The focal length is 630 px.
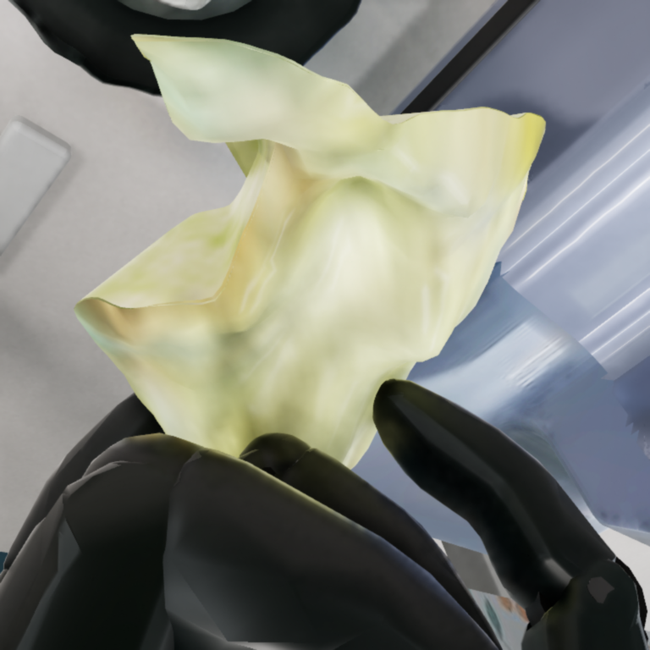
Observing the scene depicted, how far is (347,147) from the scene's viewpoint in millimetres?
68

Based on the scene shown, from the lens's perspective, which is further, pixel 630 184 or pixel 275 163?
pixel 630 184

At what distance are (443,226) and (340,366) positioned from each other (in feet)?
0.10

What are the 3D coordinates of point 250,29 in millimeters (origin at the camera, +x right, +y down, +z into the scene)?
(-61, -245, 523)

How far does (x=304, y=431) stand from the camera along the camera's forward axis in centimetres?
11.0

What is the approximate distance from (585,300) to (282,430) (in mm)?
466

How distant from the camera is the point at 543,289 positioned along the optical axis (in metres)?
0.50

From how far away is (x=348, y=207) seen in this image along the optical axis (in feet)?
0.31

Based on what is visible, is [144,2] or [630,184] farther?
[144,2]

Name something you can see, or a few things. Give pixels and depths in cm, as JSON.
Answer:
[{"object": "crumpled yellow-green wrapper", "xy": [278, 294], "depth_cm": 9.3}]

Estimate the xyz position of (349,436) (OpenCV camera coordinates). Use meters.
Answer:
(0.004, 0.020, 0.115)

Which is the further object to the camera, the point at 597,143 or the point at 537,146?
the point at 597,143

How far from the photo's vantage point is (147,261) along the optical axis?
10.1cm

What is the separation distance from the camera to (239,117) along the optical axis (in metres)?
0.06

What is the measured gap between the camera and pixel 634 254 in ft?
1.62

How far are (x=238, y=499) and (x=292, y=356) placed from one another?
61 millimetres

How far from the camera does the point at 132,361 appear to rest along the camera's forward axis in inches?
4.17

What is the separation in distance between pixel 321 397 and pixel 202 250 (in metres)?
0.03
